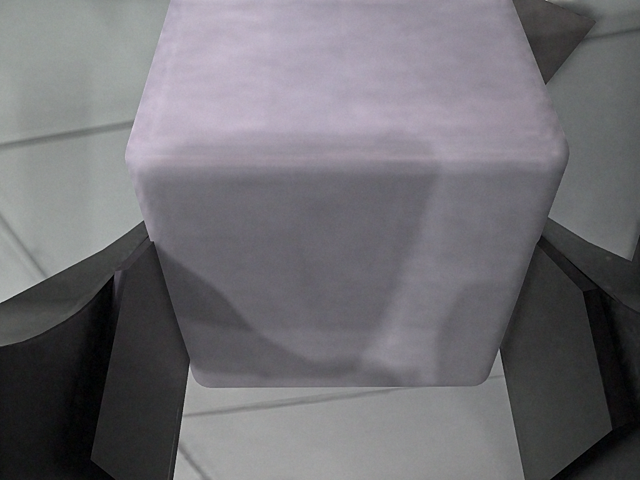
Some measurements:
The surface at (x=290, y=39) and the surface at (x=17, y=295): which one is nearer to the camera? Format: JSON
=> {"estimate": "surface at (x=17, y=295)"}
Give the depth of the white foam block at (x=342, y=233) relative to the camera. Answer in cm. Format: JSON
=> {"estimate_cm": 10.8}
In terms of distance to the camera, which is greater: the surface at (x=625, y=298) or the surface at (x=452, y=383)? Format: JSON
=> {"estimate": "surface at (x=452, y=383)"}
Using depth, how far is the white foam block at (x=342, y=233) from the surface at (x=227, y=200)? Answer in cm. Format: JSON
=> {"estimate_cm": 2.0}
